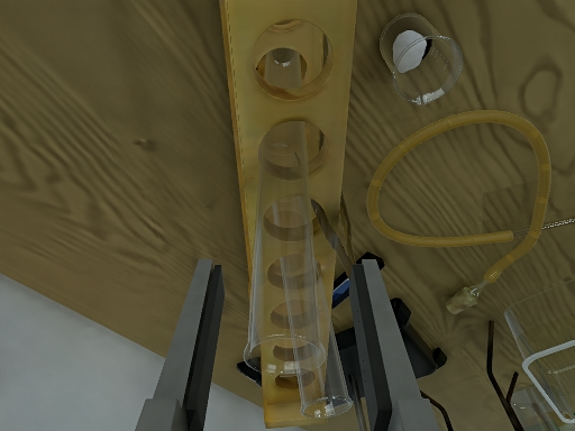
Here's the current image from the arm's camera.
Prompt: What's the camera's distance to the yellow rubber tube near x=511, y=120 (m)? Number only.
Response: 0.306

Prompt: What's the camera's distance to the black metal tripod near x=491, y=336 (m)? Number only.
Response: 0.482

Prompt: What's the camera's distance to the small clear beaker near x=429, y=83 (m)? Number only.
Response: 0.255

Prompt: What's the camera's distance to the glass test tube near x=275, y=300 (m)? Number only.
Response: 0.111

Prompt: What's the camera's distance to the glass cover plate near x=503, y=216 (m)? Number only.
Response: 0.378

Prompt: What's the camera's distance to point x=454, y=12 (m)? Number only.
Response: 0.265

